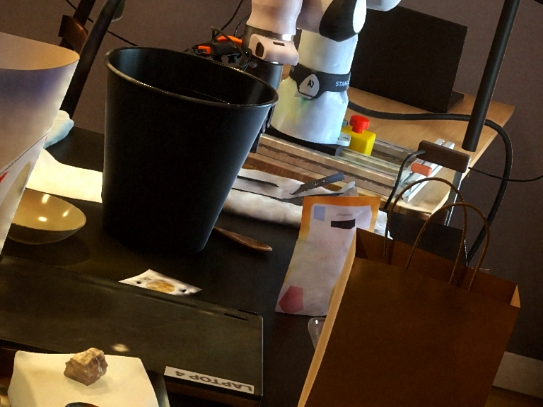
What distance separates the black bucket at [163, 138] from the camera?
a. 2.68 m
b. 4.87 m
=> a. 2.68 m
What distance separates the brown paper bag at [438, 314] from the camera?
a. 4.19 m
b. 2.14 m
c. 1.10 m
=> b. 2.14 m
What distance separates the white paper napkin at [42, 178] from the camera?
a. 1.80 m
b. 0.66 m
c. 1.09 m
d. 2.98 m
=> d. 2.98 m
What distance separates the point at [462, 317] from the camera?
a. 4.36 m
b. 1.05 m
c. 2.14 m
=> c. 2.14 m
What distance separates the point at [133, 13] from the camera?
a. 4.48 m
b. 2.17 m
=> a. 4.48 m
